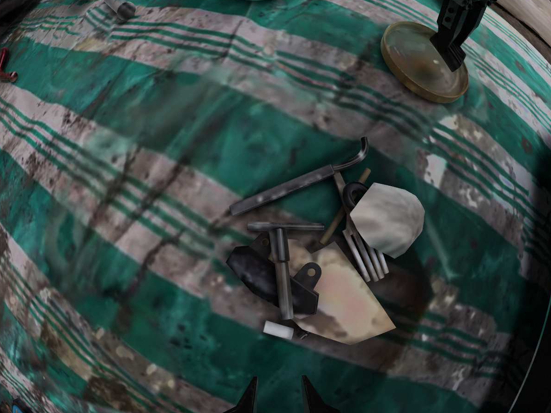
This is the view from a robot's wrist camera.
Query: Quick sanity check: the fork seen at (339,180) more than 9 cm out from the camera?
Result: Yes.
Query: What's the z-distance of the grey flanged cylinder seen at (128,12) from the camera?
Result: 22.6 cm.
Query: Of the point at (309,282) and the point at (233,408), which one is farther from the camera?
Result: The point at (309,282).
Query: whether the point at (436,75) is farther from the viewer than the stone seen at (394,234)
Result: Yes.
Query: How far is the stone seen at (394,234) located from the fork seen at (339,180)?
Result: 5.8 cm.
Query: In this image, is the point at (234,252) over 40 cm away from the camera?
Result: No.
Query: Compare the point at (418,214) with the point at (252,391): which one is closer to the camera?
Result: The point at (252,391).
